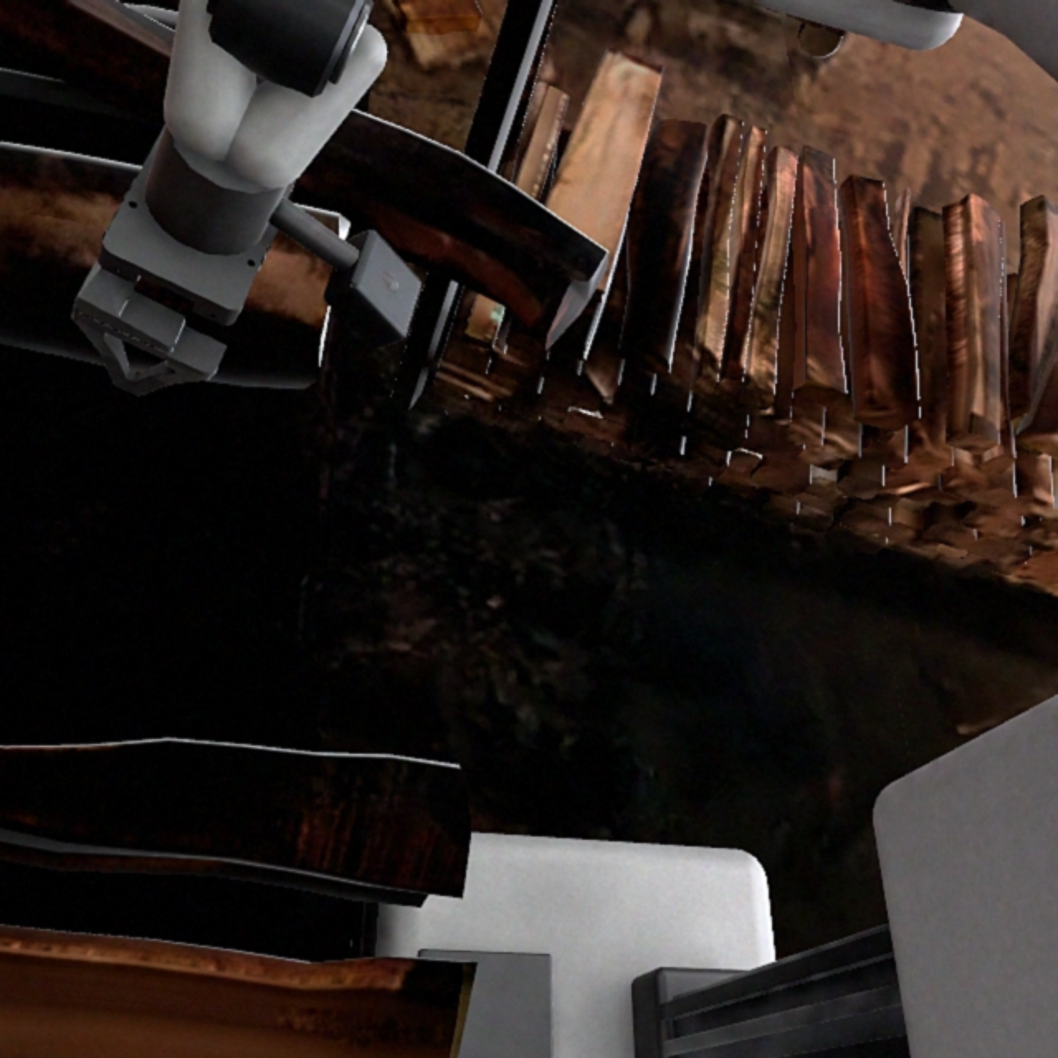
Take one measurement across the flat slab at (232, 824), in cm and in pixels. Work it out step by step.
Physical size ≈ 6.9 cm
Endpoints: (227, 877), (240, 744)
Size in pixels = √((240 − 227)² + (877 − 744)²) = 134 px
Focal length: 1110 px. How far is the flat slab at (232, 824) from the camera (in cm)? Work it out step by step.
Distance from the camera = focal length × physical size / size in pixels = 1110 × 6.9 / 134 = 57.2 cm
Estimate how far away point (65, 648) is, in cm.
61.6
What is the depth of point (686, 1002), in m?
1.080
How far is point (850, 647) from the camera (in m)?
1.790
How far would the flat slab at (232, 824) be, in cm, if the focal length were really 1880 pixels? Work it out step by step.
Distance from the camera = focal length × physical size / size in pixels = 1880 × 6.9 / 134 = 96.8 cm
